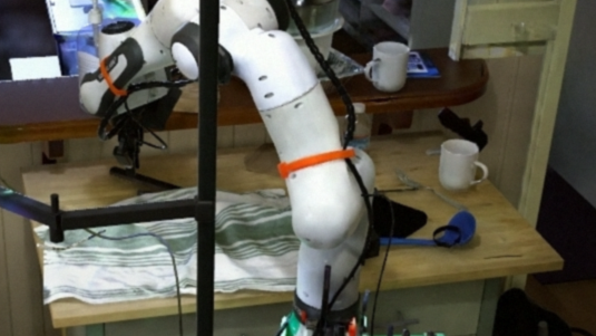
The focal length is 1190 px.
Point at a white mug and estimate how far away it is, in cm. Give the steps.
Location: (391, 64)
Edge pixels: (384, 91), (389, 41)
Size in pixels = sqrt((389 - 384)**2 + (91 - 41)**2) = 50 px
Actual size ~ 12.3 cm
Depth = focal length * actual size / size in pixels = 1190 * 12.3 / 50 = 292.7 cm
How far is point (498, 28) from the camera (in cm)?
294.5
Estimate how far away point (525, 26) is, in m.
2.930
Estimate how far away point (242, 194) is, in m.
2.635
